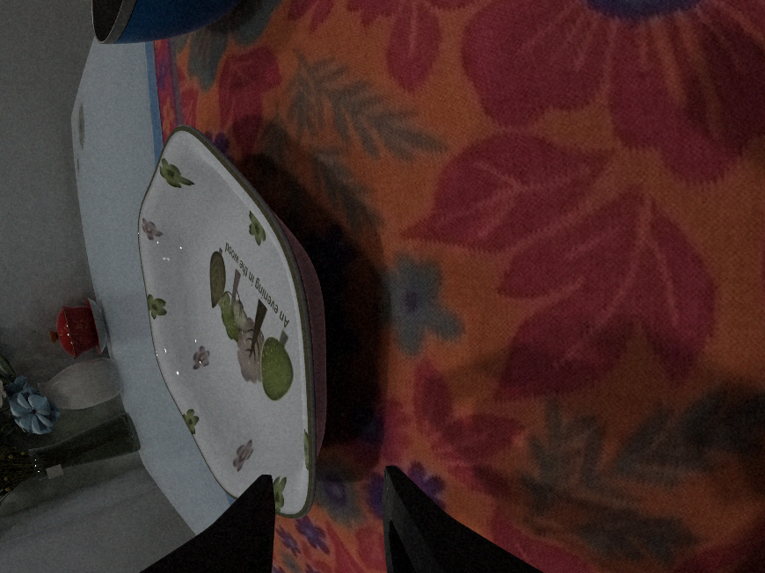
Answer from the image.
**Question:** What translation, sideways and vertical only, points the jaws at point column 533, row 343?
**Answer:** Right by 2.2 inches, then up by 1.5 inches.

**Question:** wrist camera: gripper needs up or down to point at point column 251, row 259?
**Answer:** Up.

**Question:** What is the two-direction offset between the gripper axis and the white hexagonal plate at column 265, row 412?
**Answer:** Left by 1.4 inches, then down by 1.9 inches.

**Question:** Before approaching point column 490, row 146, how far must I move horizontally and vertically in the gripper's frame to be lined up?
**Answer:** Right by 1.7 inches, then up by 3.5 inches.

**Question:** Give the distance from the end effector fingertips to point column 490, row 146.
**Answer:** Approximately 4.0 inches.

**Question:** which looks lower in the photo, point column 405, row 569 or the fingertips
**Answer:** Point column 405, row 569.

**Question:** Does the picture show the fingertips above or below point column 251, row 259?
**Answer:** Below.

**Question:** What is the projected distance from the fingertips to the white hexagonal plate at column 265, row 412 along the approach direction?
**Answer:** Approximately 4.5 inches.

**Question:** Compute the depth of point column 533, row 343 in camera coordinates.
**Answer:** Approximately 4.2 inches.

